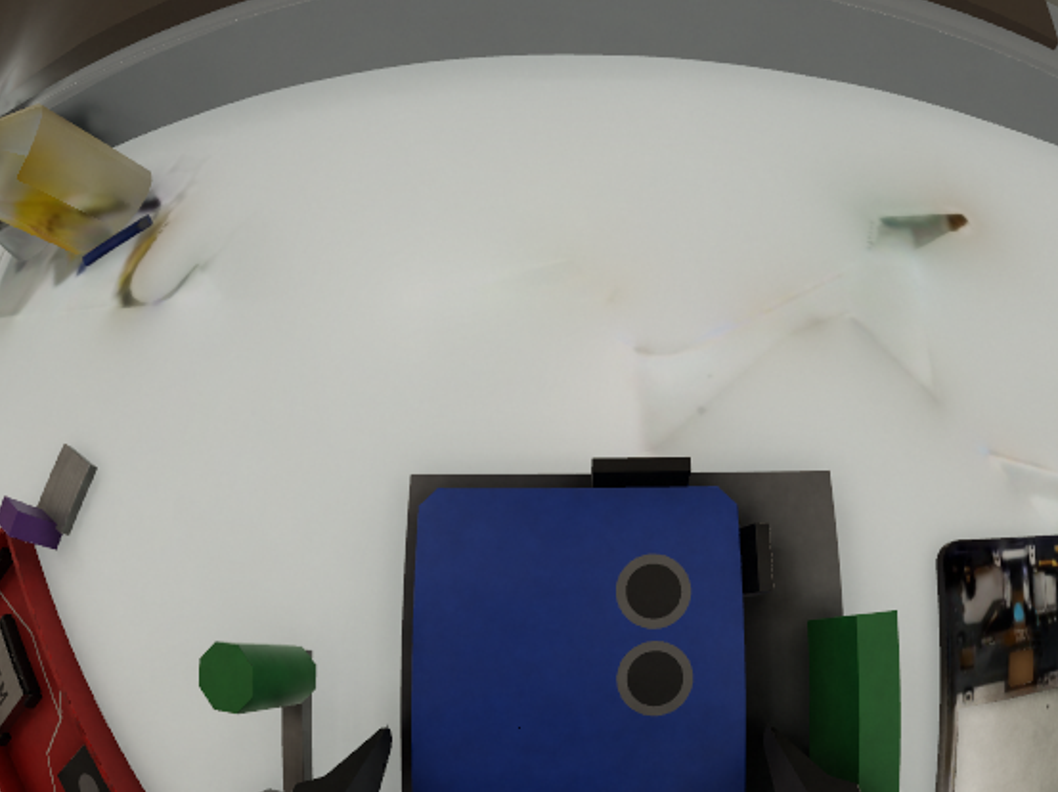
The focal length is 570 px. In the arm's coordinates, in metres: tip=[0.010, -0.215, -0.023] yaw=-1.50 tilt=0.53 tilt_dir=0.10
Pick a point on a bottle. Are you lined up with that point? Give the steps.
Bottle: pixel (37, 167)
Going straight down, the gripper lands at: (576, 710)
Error right in the image ~ -0.266 m
Error up in the image ~ 0.209 m
Image right, in the arm's axes = (cos(yaw), sin(yaw)) = (cos(-1.50), sin(-1.50)) = (0.071, -0.997)
Image up, in the arm's axes = (-sin(yaw), cos(yaw)) = (0.997, 0.071)
Move = error right * image right + error up * image up = -0.266 * (0.071, -0.997) + 0.209 * (0.997, 0.071) = (0.189, 0.280) m
New position = tip + move = (0.010, -0.215) + (0.189, 0.280) = (0.199, 0.065) m
Distance to move = sqrt(0.189**2 + 0.280**2) = 0.338 m
Lined up (within 0.02 m)? 0.338 >= 0.02, so no
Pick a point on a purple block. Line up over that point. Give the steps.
Purple block: pixel (18, 523)
Going straight down, the gripper lands at: (576, 710)
Error right in the image ~ -0.229 m
Error up in the image ~ 0.044 m
Image right, in the arm's axes = (cos(yaw), sin(yaw)) = (cos(-1.50), sin(-1.50)) = (0.071, -0.997)
Image up, in the arm's axes = (-sin(yaw), cos(yaw)) = (0.997, 0.071)
Move = error right * image right + error up * image up = -0.229 * (0.071, -0.997) + 0.044 * (0.997, 0.071) = (0.028, 0.231) m
New position = tip + move = (0.010, -0.215) + (0.028, 0.231) = (0.038, 0.016) m
Distance to move = sqrt(0.028**2 + 0.231**2) = 0.233 m
Lined up before moving (within 0.02 m)? 0.233 >= 0.02, so no
